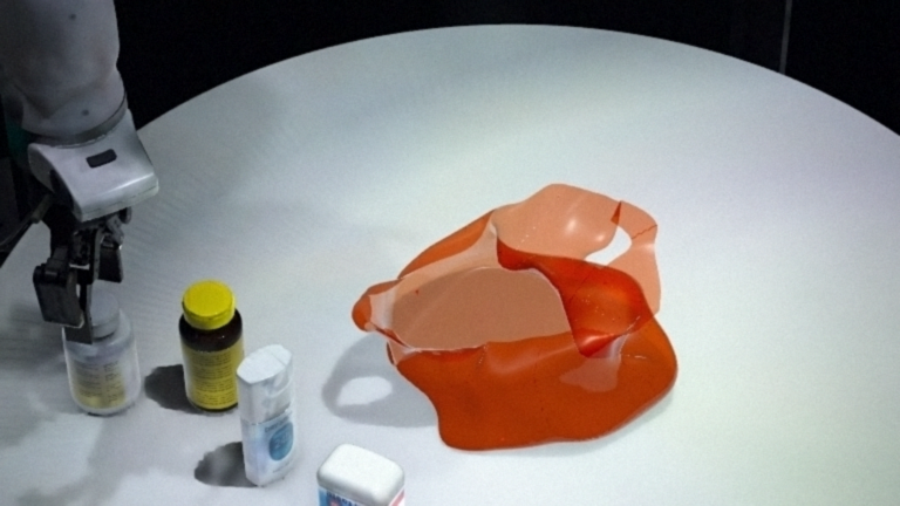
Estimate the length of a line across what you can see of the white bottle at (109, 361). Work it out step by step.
Real size ≈ 5.6 cm
Edges: (67, 368), (137, 357)
Apparent size = √((137 - 67)² + (368 - 357)²) = 71 px
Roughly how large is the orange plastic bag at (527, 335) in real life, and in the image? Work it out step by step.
Real size ≈ 21.3 cm
Edges: (425, 396), (656, 261)
Apparent size = √((656 - 425)² + (396 - 261)²) = 268 px
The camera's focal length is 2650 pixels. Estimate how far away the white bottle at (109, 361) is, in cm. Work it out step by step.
Distance from the camera = focal length × real size / apparent size = 2650 × 5.6 / 71 = 209.0 cm
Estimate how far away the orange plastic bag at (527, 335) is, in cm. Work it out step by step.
Distance from the camera = focal length × real size / apparent size = 2650 × 21.3 / 268 = 210.6 cm
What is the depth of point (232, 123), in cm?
236.1
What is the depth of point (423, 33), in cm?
244.8
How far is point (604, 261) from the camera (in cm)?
223.2
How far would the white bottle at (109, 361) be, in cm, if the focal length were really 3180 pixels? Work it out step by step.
Distance from the camera = focal length × real size / apparent size = 3180 × 5.6 / 71 = 250.8 cm
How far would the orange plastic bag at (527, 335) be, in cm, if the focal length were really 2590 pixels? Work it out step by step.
Distance from the camera = focal length × real size / apparent size = 2590 × 21.3 / 268 = 205.8 cm
